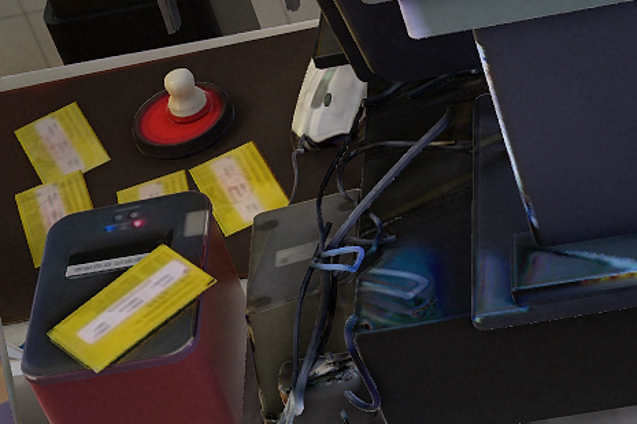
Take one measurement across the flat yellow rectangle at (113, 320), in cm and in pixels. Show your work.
Real span ≈ 9.8 cm
Edge pixels: (71, 353), (190, 261)
Span in pixels = √((190 − 71)² + (353 − 261)²) = 150 px
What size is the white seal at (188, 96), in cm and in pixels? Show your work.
Real span ≈ 4.1 cm
Edge pixels: (187, 69), (190, 122)
Span in pixels = √((190 − 187)² + (122 − 69)²) = 53 px
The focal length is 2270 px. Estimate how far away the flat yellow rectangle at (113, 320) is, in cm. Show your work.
Distance from the camera = focal length × real span / span in pixels = 2270 × 9.8 / 150 = 148.3 cm
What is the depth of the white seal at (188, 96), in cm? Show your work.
Distance from the camera = focal length × real span / span in pixels = 2270 × 4.1 / 53 = 175.6 cm
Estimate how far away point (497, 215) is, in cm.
140.7
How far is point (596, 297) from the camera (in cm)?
133.3
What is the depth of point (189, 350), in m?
1.419
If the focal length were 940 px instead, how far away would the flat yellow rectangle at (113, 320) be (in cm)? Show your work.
Distance from the camera = focal length × real span / span in pixels = 940 × 9.8 / 150 = 61.4 cm
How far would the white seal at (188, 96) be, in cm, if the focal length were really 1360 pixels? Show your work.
Distance from the camera = focal length × real span / span in pixels = 1360 × 4.1 / 53 = 105.2 cm
